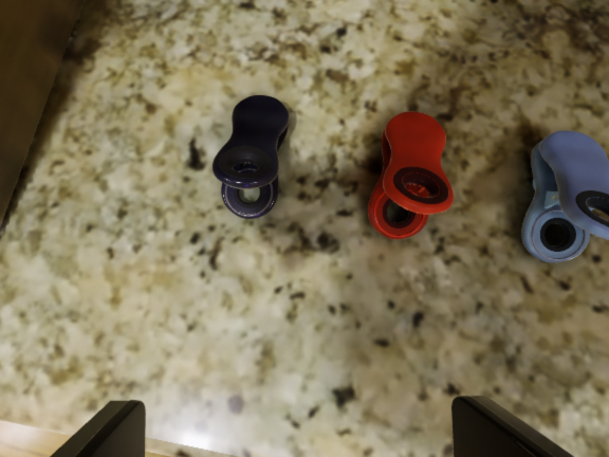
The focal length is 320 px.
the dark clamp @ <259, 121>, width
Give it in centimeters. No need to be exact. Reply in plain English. I'd estimate 3cm.
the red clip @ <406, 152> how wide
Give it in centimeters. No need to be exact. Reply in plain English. About 3cm across.
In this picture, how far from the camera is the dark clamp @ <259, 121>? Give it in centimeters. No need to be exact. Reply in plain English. About 18cm from the camera.
